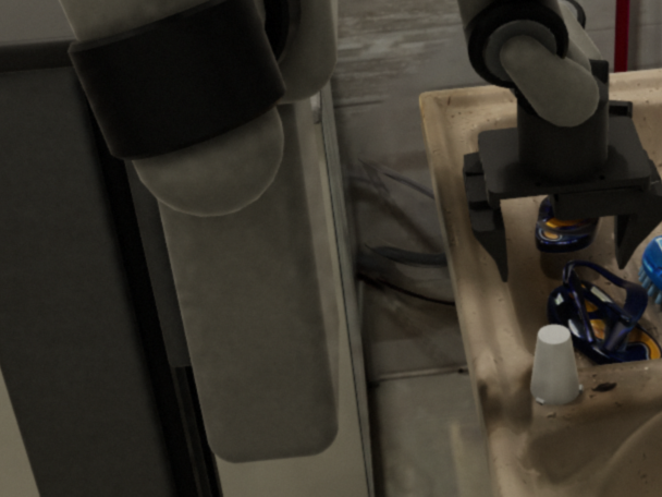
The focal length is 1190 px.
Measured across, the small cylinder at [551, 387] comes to 3.2 cm.
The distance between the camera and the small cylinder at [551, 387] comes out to 86.8 cm.
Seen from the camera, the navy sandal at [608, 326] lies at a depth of 102.9 cm.
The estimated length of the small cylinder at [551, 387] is 5.8 cm.
